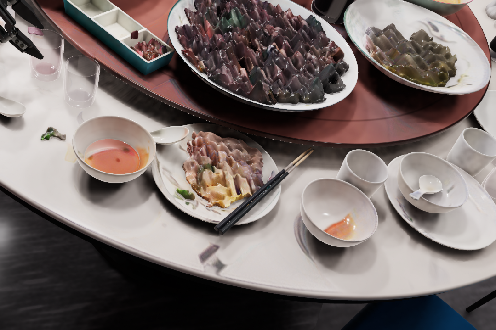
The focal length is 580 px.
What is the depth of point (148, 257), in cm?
79.1
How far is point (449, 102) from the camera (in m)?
1.137
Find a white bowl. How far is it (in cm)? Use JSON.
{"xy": [355, 214], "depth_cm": 90.5}
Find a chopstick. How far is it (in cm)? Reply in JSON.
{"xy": [262, 188], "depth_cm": 88.8}
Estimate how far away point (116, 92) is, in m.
0.995
